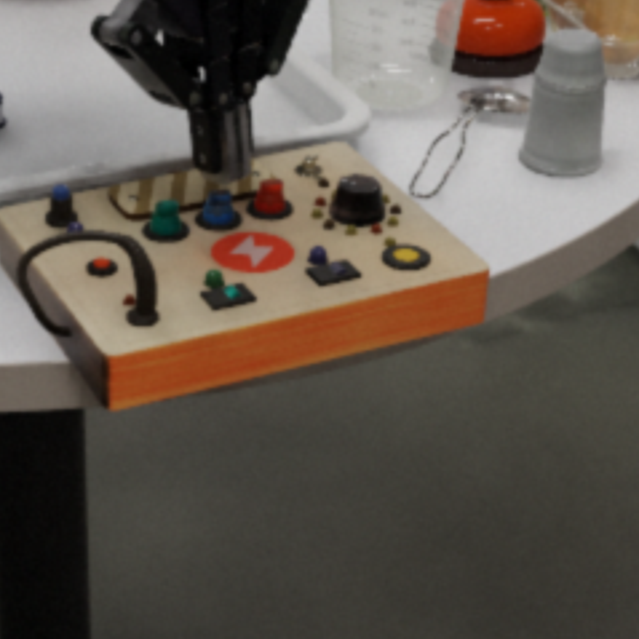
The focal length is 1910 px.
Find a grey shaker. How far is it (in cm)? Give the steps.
Pixel: (552, 113)
Edge pixels: (560, 176), (565, 29)
Apparent size = √((565 - 560)² + (176 - 29)²) = 147 px
True size ≈ 7.8 cm
Distance from the camera = focal length × true size / apparent size = 1910 × 7.8 / 147 = 101.3 cm
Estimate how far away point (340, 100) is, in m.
1.04
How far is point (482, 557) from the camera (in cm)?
193.0
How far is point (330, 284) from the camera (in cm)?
87.3
